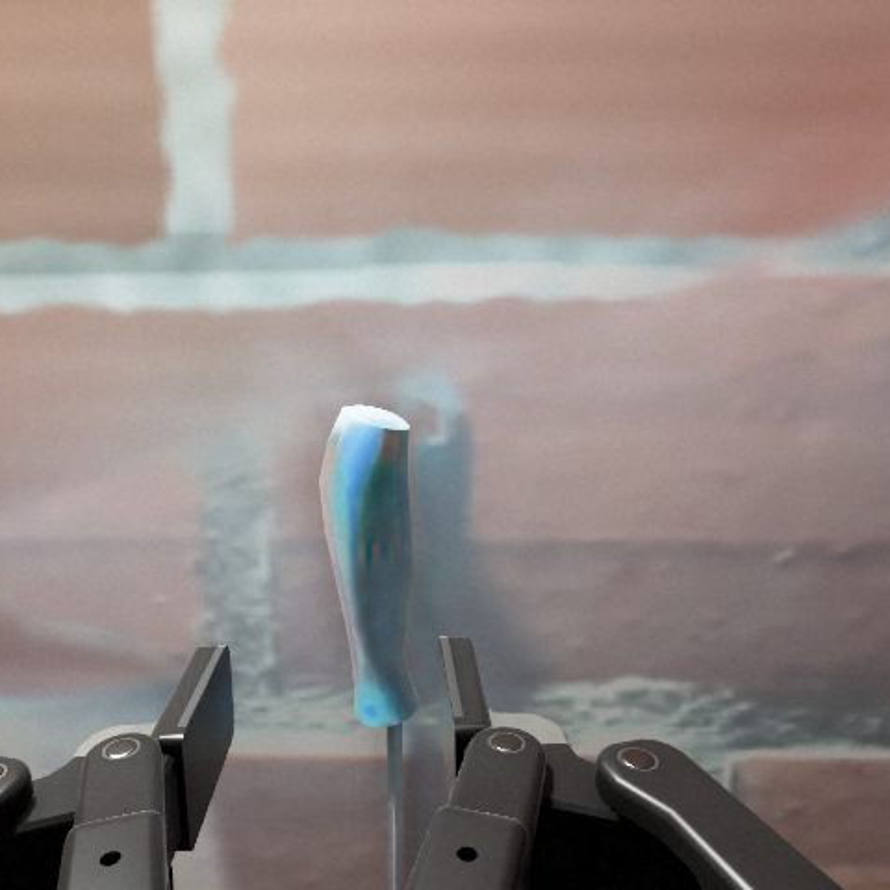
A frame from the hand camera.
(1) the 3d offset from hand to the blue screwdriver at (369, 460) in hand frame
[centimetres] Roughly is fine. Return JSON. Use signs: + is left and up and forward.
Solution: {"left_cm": -1, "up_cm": 4, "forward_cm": 4}
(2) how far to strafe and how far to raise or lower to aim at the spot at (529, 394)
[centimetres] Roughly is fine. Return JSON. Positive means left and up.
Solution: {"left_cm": -5, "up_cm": 6}
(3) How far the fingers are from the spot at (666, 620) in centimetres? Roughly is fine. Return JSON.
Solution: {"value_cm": 13}
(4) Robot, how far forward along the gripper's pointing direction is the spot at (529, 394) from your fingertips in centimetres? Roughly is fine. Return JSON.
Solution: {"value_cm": 7}
